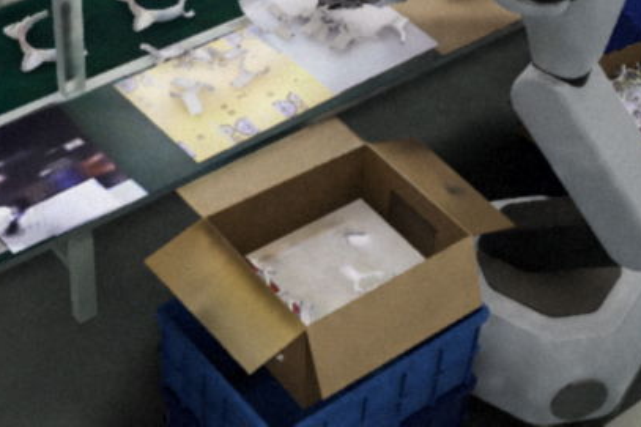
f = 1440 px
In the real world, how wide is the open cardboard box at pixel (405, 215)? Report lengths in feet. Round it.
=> 1 ft
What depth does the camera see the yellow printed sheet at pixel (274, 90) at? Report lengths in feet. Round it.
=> 10 ft
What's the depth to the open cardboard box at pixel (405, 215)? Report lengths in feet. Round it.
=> 10 ft
